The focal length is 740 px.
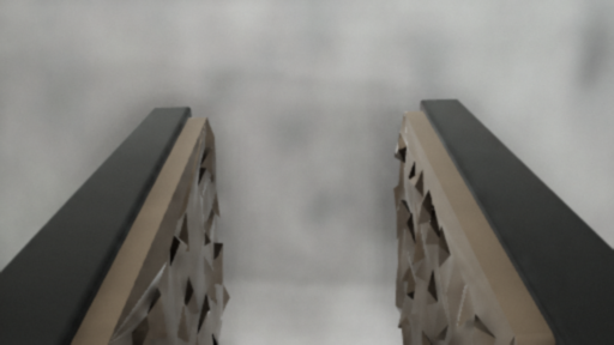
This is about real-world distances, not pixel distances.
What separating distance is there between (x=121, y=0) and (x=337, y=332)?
4.9 centimetres

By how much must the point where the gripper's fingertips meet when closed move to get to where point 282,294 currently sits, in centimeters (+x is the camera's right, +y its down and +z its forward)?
(-0.3, 1.0, 1.0)

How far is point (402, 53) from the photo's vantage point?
8.3 centimetres

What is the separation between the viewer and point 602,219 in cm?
9.1

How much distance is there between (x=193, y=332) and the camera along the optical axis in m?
0.06

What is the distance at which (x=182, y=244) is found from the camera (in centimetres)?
5.5

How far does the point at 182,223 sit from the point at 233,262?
0.03m

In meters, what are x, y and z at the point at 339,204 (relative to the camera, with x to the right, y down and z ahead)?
(0.004, 0.004, 0.089)

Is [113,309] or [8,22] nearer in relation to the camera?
[113,309]

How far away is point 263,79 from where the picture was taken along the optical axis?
0.276ft

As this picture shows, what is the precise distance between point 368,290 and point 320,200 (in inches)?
0.54

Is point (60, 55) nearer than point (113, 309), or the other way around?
point (113, 309)

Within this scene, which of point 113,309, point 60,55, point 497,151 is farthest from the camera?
point 60,55

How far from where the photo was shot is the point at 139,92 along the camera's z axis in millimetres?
84

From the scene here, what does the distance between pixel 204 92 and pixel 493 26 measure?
0.110ft

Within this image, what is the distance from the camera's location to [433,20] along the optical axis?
0.270 feet

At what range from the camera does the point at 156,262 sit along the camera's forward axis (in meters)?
0.05

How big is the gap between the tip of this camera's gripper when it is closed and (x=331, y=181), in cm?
0.7

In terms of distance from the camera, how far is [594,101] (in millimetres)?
86

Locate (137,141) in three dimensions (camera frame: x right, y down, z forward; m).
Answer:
(-0.016, -0.003, 0.068)

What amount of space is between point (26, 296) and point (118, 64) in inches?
1.82

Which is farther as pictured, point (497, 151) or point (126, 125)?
point (126, 125)

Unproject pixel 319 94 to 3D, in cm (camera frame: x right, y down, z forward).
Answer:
(0.1, -0.9, 8.5)

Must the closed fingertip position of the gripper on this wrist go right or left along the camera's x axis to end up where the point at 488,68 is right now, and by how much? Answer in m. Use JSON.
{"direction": "right", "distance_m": 0.021}

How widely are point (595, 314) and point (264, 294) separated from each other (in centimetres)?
6.0

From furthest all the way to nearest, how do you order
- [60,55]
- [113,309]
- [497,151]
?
[60,55] > [497,151] > [113,309]
